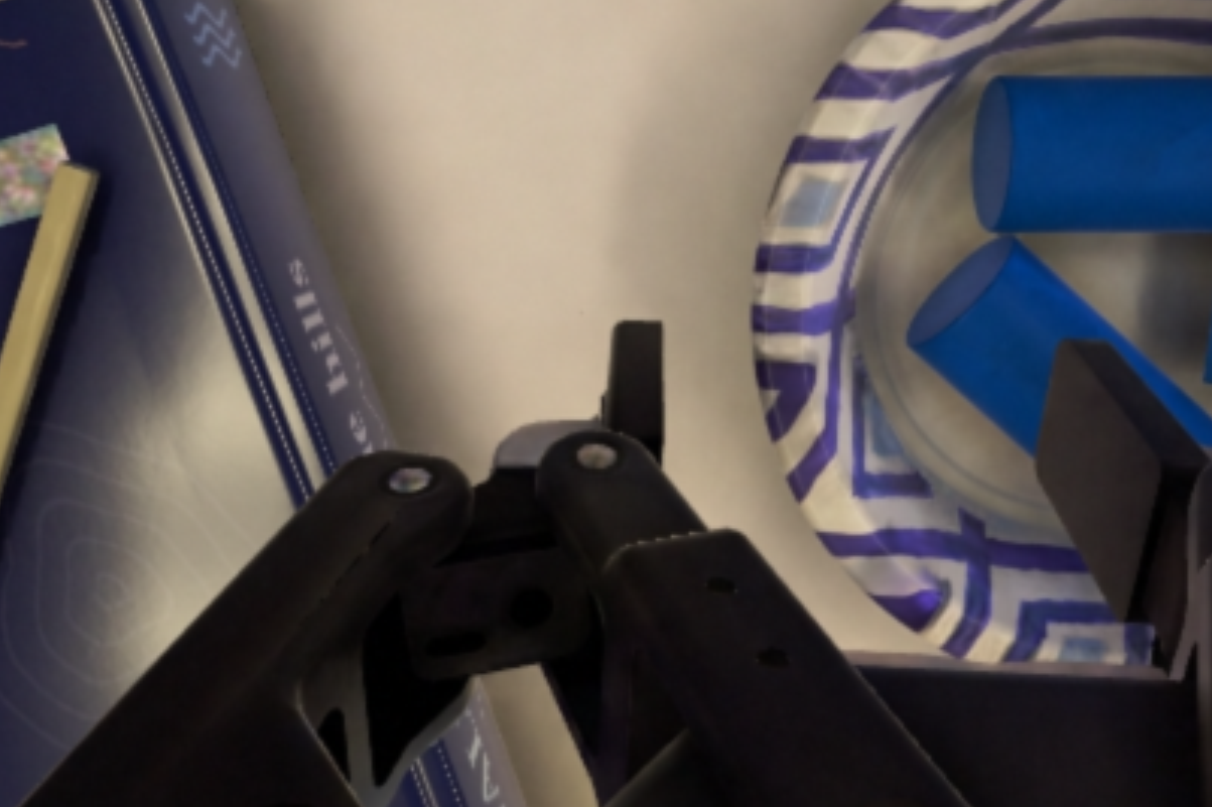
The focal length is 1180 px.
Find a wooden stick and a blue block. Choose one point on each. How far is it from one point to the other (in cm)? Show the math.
Wooden stick: at (1, 424), depth ≈ 20.6 cm
Blue block: at (1074, 146), depth ≈ 21.1 cm
Offset in the image plane ≈ 19.6 cm
Depth offset = 21.1 - 20.6 = 0.5 cm
Distance = √(offset in the image plane² + depth offset²) = √(19.6² + 0.5²) = 19.6 cm
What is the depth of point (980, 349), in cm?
21.9
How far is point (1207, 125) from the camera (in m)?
0.21
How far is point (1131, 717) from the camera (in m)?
0.09
